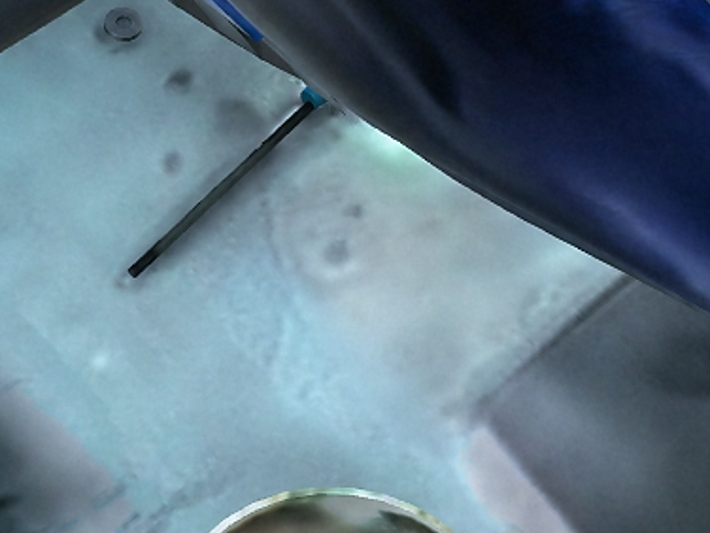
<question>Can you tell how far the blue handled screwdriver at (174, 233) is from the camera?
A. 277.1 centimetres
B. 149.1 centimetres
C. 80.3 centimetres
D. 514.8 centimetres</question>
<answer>C.</answer>
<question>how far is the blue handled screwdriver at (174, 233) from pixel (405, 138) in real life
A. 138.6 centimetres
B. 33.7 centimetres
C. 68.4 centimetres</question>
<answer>B.</answer>
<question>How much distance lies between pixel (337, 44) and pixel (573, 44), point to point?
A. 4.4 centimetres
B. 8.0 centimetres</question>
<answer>A.</answer>
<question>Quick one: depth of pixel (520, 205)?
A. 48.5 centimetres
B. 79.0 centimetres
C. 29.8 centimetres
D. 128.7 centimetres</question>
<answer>A.</answer>
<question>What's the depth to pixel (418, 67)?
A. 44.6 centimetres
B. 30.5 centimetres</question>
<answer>A.</answer>
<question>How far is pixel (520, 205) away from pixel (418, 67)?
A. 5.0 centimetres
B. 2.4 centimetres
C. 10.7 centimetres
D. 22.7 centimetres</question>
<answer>A.</answer>
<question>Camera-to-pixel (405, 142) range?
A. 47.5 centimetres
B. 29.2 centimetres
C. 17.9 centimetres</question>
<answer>A.</answer>
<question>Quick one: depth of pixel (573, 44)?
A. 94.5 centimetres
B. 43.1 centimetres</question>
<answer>B.</answer>
